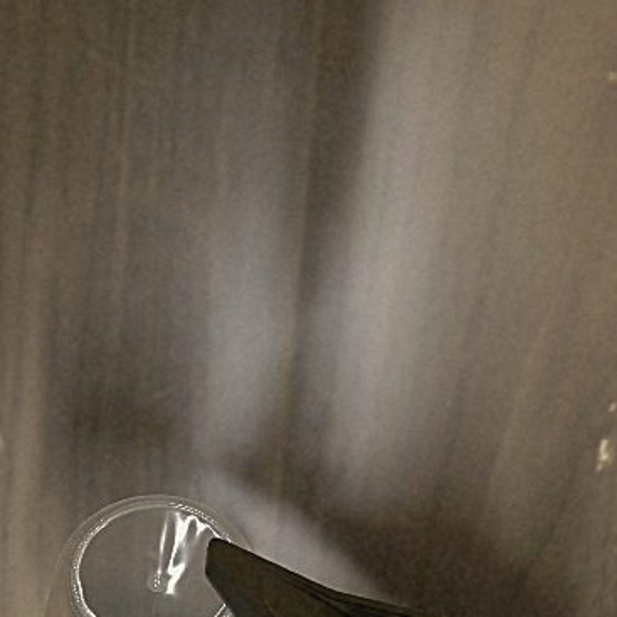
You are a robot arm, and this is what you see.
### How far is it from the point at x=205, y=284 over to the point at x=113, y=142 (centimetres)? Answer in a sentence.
The distance from the point at x=205, y=284 to the point at x=113, y=142 is 3.6 centimetres.

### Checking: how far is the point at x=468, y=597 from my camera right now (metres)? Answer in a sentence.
From where the picture was taken, the point at x=468, y=597 is about 0.232 metres away.

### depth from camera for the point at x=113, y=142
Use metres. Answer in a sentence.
The range from the camera to the point at x=113, y=142 is 0.186 metres.

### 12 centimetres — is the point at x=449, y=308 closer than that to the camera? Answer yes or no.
no

